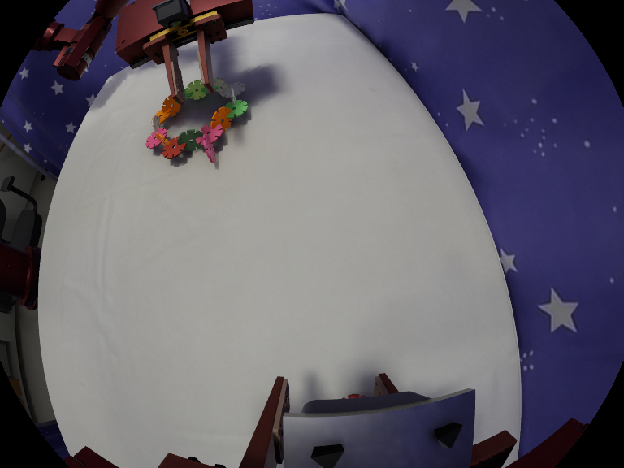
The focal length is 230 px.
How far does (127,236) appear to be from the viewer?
0.203 meters

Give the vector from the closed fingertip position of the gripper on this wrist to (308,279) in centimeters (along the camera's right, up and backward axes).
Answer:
(-1.3, 4.5, -9.0)

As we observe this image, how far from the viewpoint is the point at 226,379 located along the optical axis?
0.523ft

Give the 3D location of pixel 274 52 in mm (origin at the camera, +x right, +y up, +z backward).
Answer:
(-65, 312, -309)

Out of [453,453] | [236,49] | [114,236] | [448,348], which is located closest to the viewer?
[453,453]

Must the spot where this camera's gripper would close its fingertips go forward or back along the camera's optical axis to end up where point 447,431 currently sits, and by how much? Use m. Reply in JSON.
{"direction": "back", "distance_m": 0.079}

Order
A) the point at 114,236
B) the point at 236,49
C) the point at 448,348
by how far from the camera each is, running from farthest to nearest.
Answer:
the point at 236,49 > the point at 114,236 > the point at 448,348

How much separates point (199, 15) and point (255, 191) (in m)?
0.190

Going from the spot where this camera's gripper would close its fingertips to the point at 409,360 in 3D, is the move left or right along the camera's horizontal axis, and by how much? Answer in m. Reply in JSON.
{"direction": "right", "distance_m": 0.071}

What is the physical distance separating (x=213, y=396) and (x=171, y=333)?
0.223 feet

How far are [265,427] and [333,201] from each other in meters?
0.183

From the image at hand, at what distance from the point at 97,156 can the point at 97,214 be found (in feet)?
0.427

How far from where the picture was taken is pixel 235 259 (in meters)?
0.194

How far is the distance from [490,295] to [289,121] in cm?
28.6

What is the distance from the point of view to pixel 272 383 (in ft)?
0.522

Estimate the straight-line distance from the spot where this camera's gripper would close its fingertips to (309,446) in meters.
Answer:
0.096

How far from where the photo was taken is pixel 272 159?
0.227m

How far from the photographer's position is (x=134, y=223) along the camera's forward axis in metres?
0.208

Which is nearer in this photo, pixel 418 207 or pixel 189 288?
pixel 189 288

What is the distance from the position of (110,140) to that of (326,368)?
443 millimetres

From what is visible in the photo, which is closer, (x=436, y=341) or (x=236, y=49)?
(x=436, y=341)

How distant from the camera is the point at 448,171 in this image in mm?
221

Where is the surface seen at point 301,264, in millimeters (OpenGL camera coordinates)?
(-8, -25, -192)

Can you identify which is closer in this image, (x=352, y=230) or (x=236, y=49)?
(x=352, y=230)

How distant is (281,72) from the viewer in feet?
0.931

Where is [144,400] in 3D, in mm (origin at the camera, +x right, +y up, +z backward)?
(-168, -166, -146)

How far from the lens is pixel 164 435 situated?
13.4 cm
